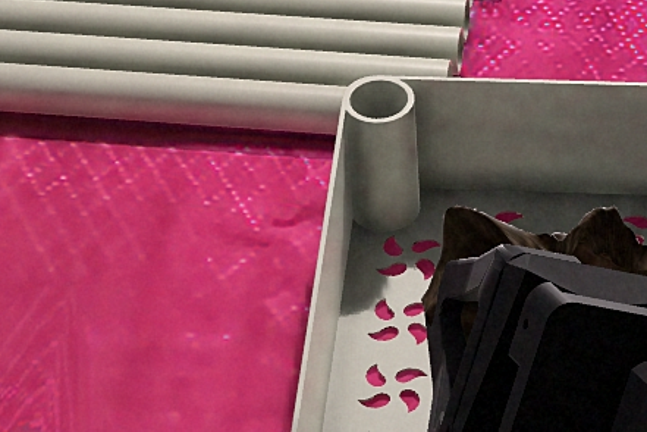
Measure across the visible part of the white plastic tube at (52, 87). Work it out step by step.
Real size ≈ 1.7 cm
Opposite edges: (50, 114), (54, 66)
Apparent size = √((54 - 50)² + (114 - 66)²) = 48 px
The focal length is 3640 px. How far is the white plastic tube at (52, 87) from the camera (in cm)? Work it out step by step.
Distance from the camera = focal length × real size / apparent size = 3640 × 1.7 / 48 = 128.9 cm
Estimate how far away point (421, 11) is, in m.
1.344
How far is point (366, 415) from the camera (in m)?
1.206
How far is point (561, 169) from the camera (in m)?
1.277
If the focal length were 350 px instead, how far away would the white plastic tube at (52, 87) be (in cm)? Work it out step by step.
Distance from the camera = focal length × real size / apparent size = 350 × 1.7 / 48 = 12.4 cm
